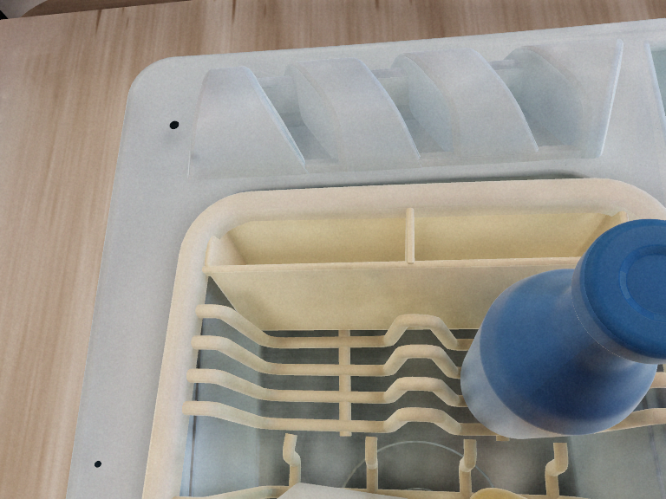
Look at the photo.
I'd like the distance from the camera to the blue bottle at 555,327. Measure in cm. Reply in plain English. About 8.5 cm from the camera.
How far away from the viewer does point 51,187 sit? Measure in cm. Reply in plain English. I'd estimate 26.5 cm.
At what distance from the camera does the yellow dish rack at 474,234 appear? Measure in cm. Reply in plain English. Depth: 15.6 cm.
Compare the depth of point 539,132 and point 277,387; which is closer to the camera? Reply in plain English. Point 539,132 sits closer.
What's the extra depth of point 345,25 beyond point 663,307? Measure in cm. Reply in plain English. Roughly 21.5 cm farther from the camera.
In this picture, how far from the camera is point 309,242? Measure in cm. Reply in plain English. Close to 16.2 cm.
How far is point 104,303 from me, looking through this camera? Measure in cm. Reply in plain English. It's roughly 15.3 cm from the lens.
